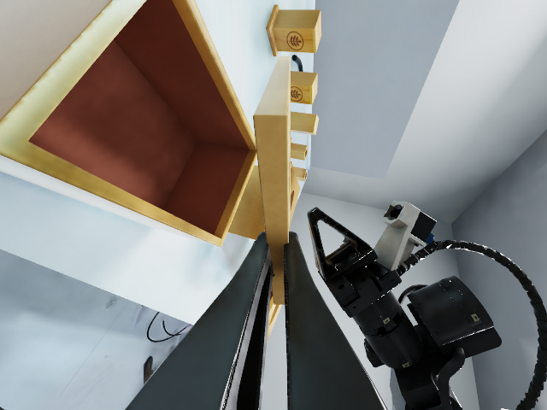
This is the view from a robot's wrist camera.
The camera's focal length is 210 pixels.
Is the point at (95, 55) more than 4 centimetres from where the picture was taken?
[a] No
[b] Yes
[b] Yes
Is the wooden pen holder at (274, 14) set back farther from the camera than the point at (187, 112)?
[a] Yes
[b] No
[a] Yes
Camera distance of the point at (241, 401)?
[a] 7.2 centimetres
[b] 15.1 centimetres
[a] 7.2 centimetres
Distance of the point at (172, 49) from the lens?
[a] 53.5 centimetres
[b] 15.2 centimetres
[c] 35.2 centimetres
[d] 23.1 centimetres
[b] 15.2 centimetres
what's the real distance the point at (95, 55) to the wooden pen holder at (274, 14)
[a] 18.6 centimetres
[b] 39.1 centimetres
[b] 39.1 centimetres
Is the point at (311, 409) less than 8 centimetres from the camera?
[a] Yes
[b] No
[a] Yes
